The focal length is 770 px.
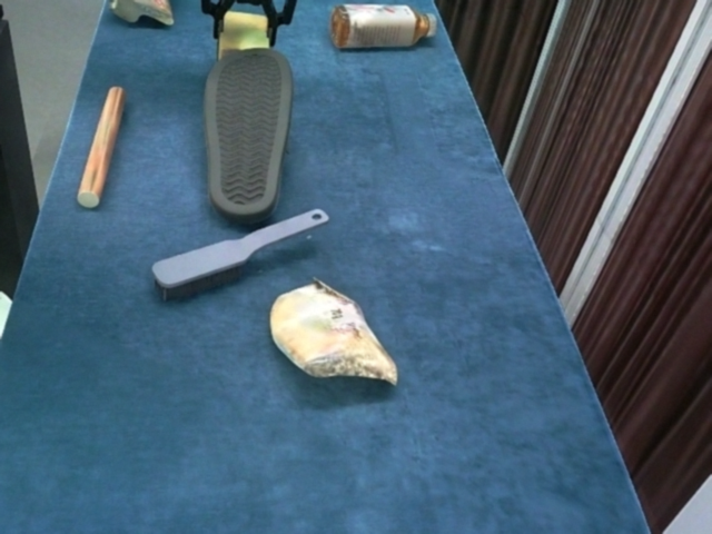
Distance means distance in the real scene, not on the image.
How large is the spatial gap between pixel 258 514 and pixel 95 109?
2.115 feet

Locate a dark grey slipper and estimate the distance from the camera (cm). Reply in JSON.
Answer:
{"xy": [265, 95], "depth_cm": 98.1}

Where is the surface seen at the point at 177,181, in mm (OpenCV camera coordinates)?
(-222, -106, 956)

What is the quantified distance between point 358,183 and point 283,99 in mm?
145

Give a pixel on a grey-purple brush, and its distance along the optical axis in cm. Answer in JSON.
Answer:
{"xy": [215, 257], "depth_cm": 82.4}

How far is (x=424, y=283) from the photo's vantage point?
888 millimetres

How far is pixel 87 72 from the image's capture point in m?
1.11

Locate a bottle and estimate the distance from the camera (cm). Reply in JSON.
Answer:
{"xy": [376, 22], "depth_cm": 126.2}

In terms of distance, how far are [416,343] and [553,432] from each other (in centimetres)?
16.5

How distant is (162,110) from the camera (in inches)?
42.07

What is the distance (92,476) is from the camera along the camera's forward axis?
0.65m

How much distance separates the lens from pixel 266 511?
64.8cm

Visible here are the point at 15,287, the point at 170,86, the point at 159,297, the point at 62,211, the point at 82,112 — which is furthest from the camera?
the point at 15,287

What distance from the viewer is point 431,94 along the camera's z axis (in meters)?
1.22

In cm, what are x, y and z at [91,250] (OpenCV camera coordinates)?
(-29.1, -1.8, 84.4)

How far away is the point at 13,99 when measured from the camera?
1.24 metres

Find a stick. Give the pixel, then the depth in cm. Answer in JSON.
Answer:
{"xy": [105, 139], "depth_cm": 95.7}

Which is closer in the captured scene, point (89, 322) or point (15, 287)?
point (89, 322)

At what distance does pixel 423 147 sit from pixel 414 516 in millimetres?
585

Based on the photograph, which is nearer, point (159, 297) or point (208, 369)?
point (208, 369)

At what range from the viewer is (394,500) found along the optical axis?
672 mm
